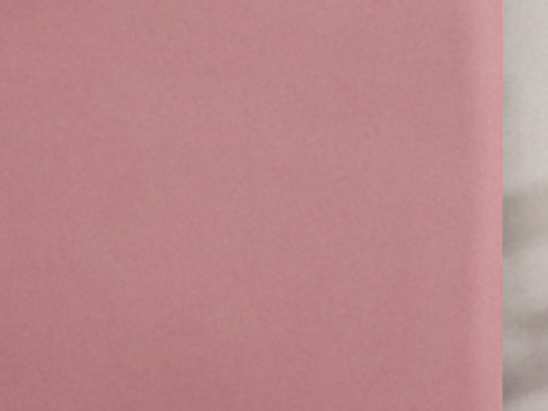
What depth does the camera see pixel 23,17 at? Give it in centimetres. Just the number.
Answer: 16
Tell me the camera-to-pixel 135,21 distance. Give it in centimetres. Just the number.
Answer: 16
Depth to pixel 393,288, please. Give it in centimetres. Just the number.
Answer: 18
